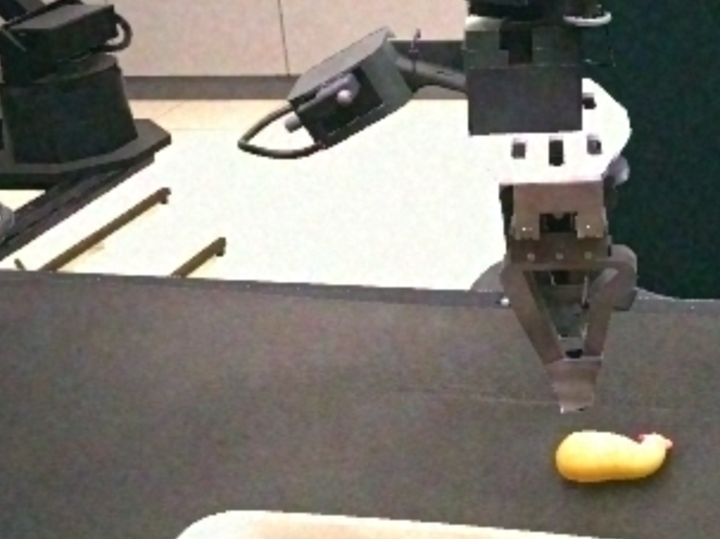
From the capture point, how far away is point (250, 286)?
38.35 inches

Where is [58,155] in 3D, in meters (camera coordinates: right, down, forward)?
(-0.240, -0.091, 1.191)

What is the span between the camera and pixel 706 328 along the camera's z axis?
32.85 inches

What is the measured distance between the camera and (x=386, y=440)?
0.750 m

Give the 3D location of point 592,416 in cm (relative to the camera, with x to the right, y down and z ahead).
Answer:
(11.8, 7.4, 75.0)

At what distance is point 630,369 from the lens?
0.796 metres

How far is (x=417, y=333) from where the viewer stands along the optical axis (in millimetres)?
871

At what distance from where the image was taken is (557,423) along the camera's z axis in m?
0.747

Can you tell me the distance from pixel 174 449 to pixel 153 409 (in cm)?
5.3

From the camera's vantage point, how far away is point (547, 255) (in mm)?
588

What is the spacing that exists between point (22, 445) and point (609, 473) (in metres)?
0.312

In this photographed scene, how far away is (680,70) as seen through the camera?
1.260 m

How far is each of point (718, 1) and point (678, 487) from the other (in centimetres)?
68.3

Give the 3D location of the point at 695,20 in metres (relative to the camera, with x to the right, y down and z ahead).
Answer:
(0.283, -0.211, 1.254)

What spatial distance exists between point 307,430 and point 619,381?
16.6 centimetres

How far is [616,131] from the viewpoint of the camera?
0.611 m

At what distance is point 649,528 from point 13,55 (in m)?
0.711
